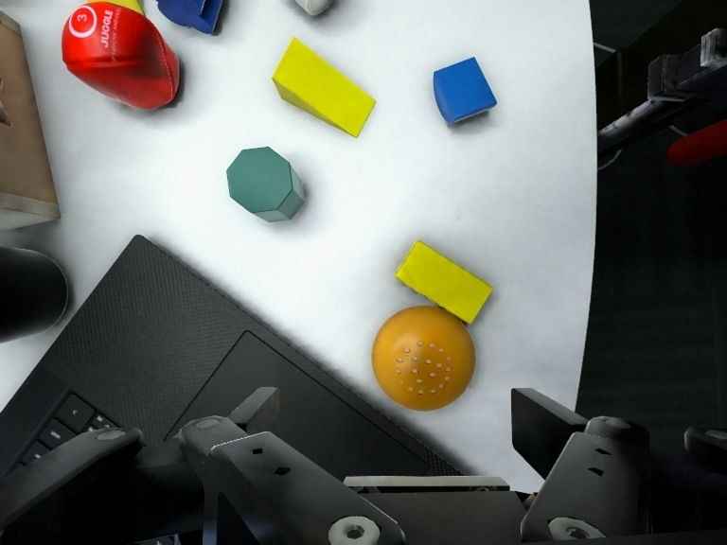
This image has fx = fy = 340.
Checking: how far is the yellow wedge block at pixel <317, 95> from my camera right now?

Roughly 225 millimeters.

Depth reading at the orange toy bun at pixel <431, 345>?

I'd estimate 221 millimeters.

Find the real distance, not the image one, between pixel <294, 282> and the green octagonal block at pixel <271, 200>.

Somewhere around 64 millimeters.

Give me the direct distance from the yellow wedge block at pixel <317, 95> to the orange toy bun at pixel <431, 345>.

Around 180 millimeters, point to point.

Say how far the blue small block at pixel <455, 101> is from the red juggling ball at pixel <139, 79>.

Approximately 195 millimeters.

For this photo, is pixel <674, 186> or the green octagonal block at pixel <271, 200> closer to the camera?

The green octagonal block at pixel <271, 200> sits closer.

What's the z-distance of the blue small block at pixel <455, 101> from the camera?

I'd estimate 222 millimeters.

